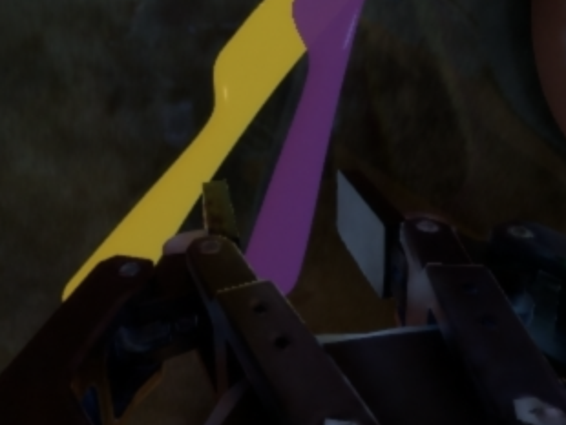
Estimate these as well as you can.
how much farther the yellow knife at column 260, row 51 is than point column 539, row 420: 3.0 in.
range to point column 225, row 272: 4.5 in.
distance camera to point column 225, row 416: 3.4 in.
farther from viewpoint point column 461, row 371 vs point column 123, row 349: Point column 123, row 349.
3D distance between the yellow knife at column 260, row 51 and point column 539, row 420: 4.4 in.
